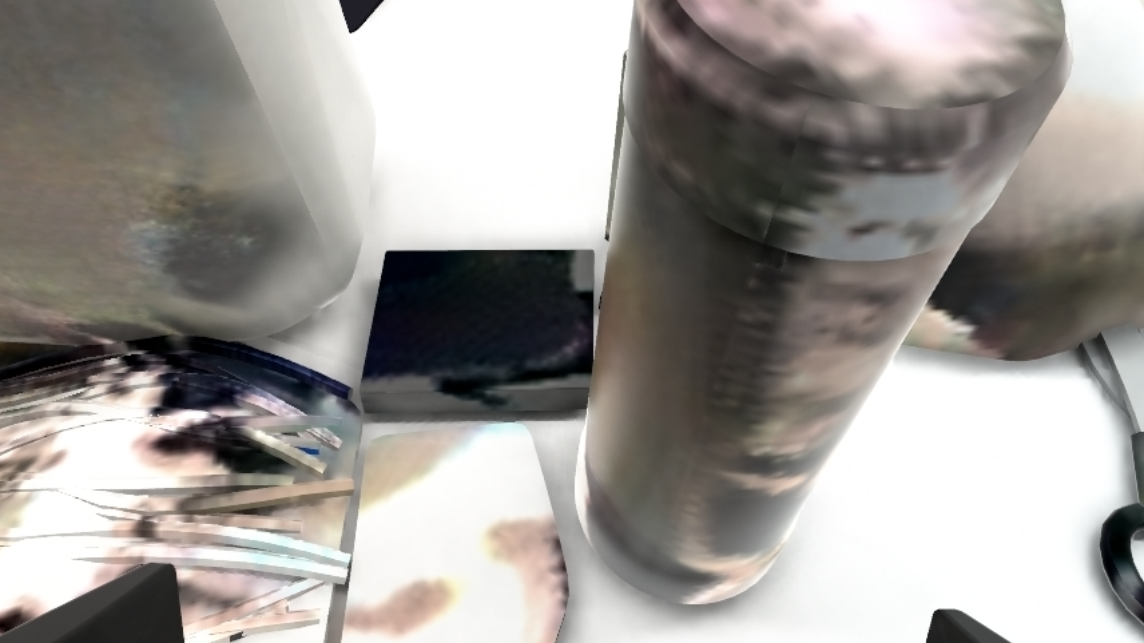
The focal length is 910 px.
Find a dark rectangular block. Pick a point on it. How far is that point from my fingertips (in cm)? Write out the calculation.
Where the fingertips would meet: at (554, 626), depth ≈ 11.0 cm
Dark rectangular block: at (449, 330), depth ≈ 30.5 cm
Ahead = object depth - fingertip depth = 30.5 - 11.0 = 19.5 cm
Right of the fingertips ≈ -4.1 cm
Down from the fingertips ≈ -2.4 cm
Total distance = √(ahead² + right² + down²) = √(19.5² + (-4.1)² + (-2.4)²) = 20.1 cm
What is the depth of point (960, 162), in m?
0.12
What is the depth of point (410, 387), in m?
0.29
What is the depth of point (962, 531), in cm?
28.8
